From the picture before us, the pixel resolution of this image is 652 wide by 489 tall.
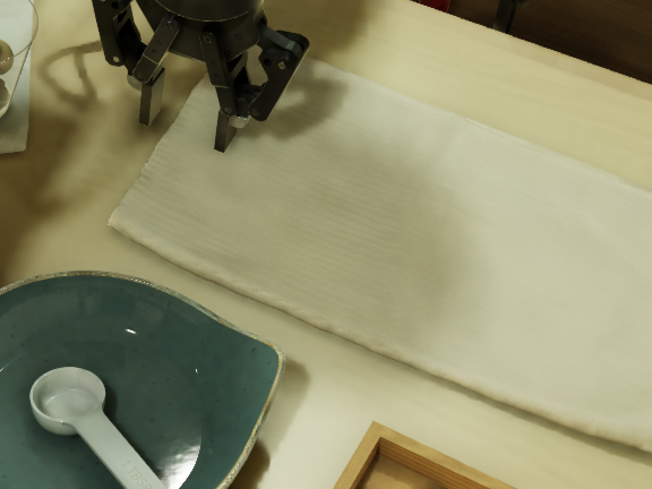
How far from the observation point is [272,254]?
1085 millimetres

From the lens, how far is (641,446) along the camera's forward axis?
102.4 cm

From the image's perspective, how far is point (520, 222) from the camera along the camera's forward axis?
113.6 centimetres

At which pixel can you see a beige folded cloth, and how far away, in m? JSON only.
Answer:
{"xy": [410, 271], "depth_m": 1.091}

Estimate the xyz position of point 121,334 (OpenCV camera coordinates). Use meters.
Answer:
(-0.120, 0.053, 1.025)

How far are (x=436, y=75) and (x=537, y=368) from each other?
0.270 meters

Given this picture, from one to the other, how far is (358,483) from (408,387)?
8.4cm

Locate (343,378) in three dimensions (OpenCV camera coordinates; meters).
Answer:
(0.010, 0.080, 1.037)

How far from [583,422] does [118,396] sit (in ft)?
0.893

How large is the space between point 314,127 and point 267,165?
0.052 meters

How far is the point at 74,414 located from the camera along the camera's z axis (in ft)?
3.211

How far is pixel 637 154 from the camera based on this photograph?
3.950 ft

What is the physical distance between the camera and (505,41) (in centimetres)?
126.6

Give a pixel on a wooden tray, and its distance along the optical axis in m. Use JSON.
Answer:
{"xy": [414, 455], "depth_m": 0.978}

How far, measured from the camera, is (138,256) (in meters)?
1.079

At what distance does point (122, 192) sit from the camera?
1.113m

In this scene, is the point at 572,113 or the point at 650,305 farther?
the point at 572,113

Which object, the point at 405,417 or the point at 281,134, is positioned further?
the point at 281,134

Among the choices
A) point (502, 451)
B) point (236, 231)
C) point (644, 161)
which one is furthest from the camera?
point (644, 161)

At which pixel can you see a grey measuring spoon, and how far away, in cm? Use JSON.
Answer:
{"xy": [58, 411], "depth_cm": 98.0}
